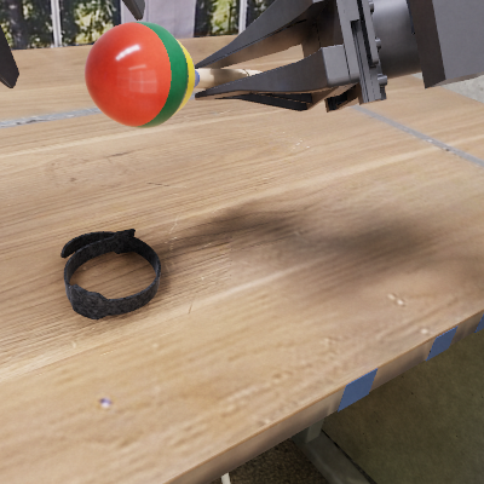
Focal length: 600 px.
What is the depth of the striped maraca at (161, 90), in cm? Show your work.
True size ≈ 5.0 cm
Edges: (145, 128), (182, 46)
Apparent size = √((182 − 145)² + (128 − 46)²) = 90 px
Depth = focal length × true size / apparent size = 600 × 5.0 / 90 = 33.3 cm
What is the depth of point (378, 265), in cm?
49.3
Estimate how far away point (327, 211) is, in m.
0.56
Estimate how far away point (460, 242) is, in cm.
54.0
